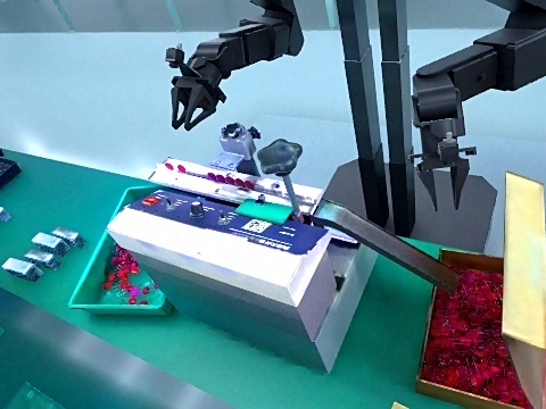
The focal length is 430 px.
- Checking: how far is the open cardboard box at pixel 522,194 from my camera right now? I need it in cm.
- The camera is 60.3 cm from the open cardboard box at pixel 522,194.
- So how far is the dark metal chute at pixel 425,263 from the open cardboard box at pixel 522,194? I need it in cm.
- Best guess: 17.5 cm.
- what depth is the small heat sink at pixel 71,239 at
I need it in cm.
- Around 112.8 cm.
